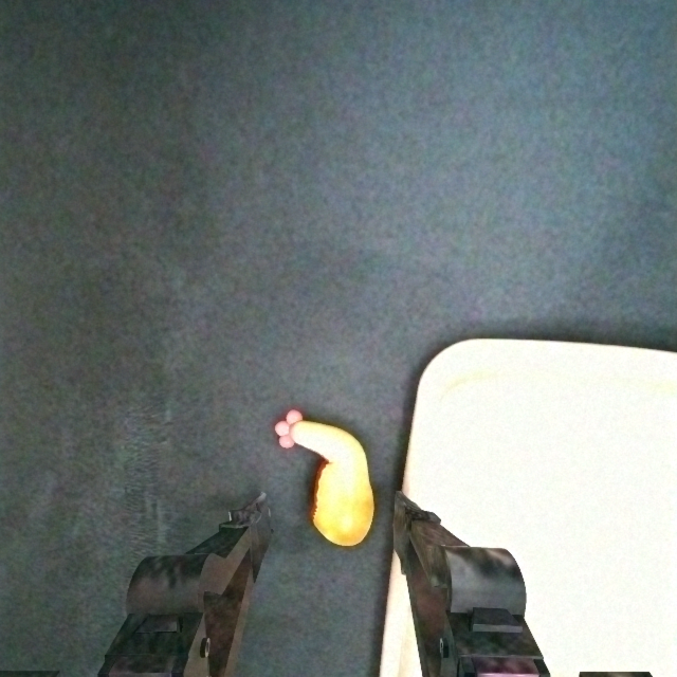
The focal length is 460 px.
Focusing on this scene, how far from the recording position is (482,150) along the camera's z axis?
0.177 meters

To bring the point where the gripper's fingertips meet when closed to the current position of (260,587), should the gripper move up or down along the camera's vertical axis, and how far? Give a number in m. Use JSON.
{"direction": "down", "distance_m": 0.045}

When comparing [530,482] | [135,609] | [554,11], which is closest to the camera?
[135,609]

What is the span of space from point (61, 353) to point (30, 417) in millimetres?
34

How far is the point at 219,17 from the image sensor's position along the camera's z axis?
0.168 meters

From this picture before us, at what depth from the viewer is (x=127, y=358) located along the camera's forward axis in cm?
19.5

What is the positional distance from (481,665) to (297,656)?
0.519 ft

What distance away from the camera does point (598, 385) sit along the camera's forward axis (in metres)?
0.188

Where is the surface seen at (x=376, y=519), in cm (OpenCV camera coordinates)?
(1.7, 8.3, 21.0)

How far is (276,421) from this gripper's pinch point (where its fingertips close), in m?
0.044

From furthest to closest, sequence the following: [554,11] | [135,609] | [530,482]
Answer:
[530,482]
[554,11]
[135,609]

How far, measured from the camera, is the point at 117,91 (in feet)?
0.569

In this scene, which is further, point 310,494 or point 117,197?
point 310,494

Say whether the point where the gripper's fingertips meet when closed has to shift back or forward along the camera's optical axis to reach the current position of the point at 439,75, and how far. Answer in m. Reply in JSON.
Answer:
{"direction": "back", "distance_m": 0.025}

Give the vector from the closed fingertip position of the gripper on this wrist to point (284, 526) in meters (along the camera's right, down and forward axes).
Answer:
(-0.022, 0.013, 0.015)

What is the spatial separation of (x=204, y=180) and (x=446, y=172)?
0.095 metres

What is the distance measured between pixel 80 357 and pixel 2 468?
6.6 centimetres

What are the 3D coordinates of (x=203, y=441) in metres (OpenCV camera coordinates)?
(-0.060, 0.046, 0.203)

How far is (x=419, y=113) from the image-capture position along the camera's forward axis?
0.174 meters

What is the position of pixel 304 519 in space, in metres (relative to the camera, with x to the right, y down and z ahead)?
(-0.016, 0.083, 0.210)

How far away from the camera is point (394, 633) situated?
0.208 meters

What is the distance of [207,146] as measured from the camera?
0.177 meters

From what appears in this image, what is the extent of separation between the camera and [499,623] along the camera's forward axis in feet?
0.365

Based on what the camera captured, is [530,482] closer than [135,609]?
No

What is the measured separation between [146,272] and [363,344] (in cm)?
9.4

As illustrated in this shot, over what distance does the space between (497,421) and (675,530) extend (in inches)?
3.64
